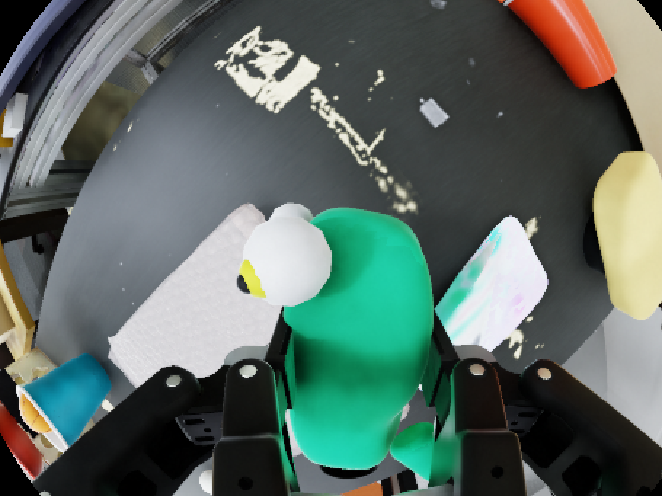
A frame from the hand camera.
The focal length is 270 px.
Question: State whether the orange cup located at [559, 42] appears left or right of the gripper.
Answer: right

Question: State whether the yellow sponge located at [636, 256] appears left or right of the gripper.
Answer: right

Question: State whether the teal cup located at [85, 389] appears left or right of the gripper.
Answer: left

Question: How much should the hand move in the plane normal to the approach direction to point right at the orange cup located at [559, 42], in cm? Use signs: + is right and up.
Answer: [17.2, 18.4]

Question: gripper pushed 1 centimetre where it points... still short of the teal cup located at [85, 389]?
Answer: yes

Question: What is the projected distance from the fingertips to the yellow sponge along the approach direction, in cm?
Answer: 1.9

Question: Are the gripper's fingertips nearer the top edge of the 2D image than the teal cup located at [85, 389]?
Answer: yes

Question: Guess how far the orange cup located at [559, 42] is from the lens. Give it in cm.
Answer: 11.8

